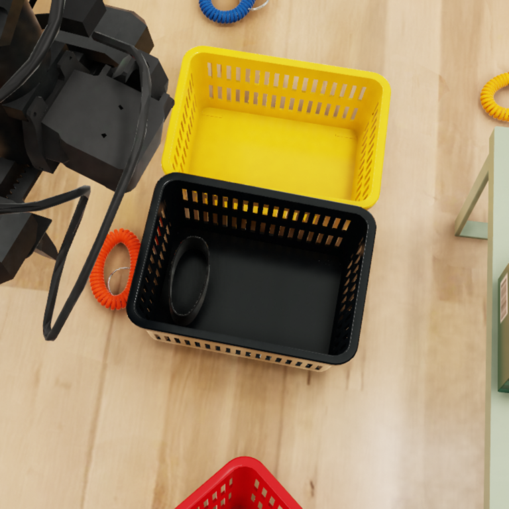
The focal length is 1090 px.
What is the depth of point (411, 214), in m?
0.818
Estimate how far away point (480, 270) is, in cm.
80.2
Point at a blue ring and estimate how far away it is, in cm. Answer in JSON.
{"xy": [240, 10], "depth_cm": 87.4}
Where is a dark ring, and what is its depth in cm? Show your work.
Location: (195, 241)
Opposite edges: (182, 325), (194, 236)
Size in the image = √((194 − 182)² + (325 − 236)²) = 90 px
Actual size ≈ 6.4 cm
Distance = focal length × actual size ÷ size in the image = 1090 × 6.4 ÷ 90 = 77.5 cm
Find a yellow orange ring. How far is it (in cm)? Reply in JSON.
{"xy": [504, 79], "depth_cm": 86.2}
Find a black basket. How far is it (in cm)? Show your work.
Location: (305, 299)
Opposite edges: (139, 251), (366, 294)
Size in the image = √((366 − 139)² + (294 − 251)²) = 231 px
Actual size ≈ 15.2 cm
Distance = focal length × actual size ÷ size in the image = 1090 × 15.2 ÷ 231 = 71.7 cm
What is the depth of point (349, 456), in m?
0.738
